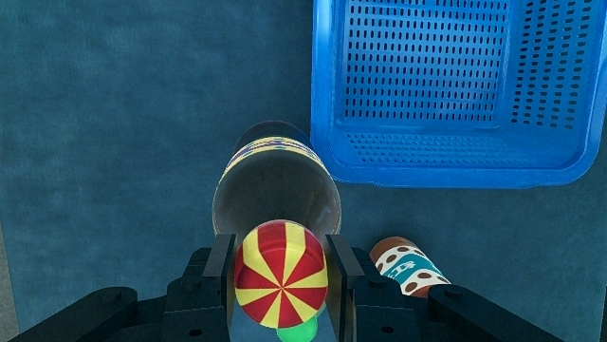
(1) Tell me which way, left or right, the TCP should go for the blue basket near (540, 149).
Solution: right
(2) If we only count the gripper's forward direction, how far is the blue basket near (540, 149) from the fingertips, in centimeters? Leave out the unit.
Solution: 27.9
